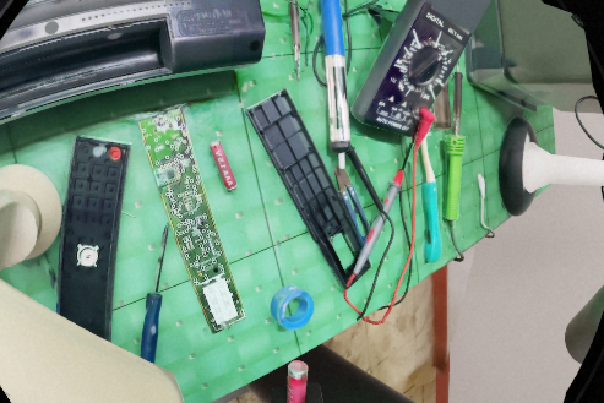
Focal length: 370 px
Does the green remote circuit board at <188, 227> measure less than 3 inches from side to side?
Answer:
yes
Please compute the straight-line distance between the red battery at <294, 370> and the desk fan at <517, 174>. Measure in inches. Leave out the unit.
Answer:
21.6
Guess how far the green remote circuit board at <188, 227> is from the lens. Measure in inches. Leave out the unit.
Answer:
11.5
